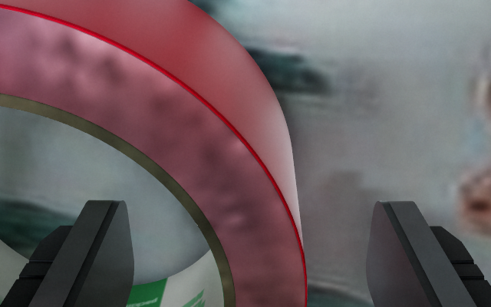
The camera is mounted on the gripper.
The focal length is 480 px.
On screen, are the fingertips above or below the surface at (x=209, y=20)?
below
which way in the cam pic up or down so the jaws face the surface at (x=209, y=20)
up
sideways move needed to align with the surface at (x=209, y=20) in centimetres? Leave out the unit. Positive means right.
-0.9
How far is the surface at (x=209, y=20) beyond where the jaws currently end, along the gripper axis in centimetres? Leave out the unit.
2.3
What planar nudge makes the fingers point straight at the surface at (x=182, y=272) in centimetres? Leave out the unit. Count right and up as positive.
[-1.9, -3.0]
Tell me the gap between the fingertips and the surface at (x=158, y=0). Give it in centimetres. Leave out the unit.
5.2
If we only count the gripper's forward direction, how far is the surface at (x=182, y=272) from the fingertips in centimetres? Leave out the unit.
2.6
